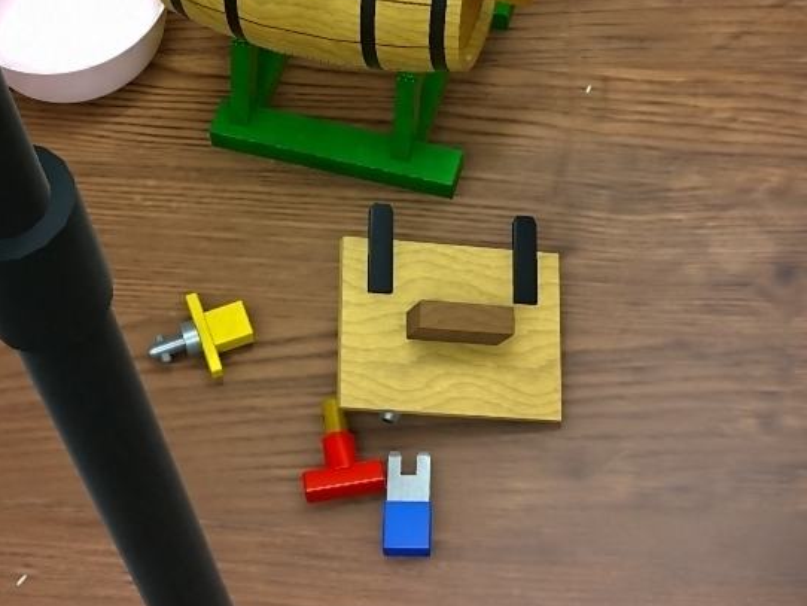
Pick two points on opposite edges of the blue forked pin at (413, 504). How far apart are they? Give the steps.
Actual size ~ 2.2 cm
Edge pixels: (384, 504), (431, 504)
Apparent size = 431 - 384 = 47 px
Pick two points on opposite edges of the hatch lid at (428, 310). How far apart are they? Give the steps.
Actual size ~ 10.9 cm
Edge pixels: (339, 305), (559, 318)
Apparent size = sqrt((559 - 339)**2 + (318 - 305)**2) = 220 px
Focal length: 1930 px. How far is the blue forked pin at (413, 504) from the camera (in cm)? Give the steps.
Distance from the camera = focal length * actual size / apparent size = 1930 * 2.2 / 47 = 90.3 cm
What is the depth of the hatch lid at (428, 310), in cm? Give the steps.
Distance from the camera = focal length * actual size / apparent size = 1930 * 10.9 / 220 = 95.6 cm
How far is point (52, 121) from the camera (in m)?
1.039
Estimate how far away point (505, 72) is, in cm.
103.5
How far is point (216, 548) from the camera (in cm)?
89.8
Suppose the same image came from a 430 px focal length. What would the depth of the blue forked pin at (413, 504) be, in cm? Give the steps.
Distance from the camera = focal length * actual size / apparent size = 430 * 2.2 / 47 = 20.1 cm
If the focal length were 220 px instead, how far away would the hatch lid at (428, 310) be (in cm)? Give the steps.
Distance from the camera = focal length * actual size / apparent size = 220 * 10.9 / 220 = 10.9 cm
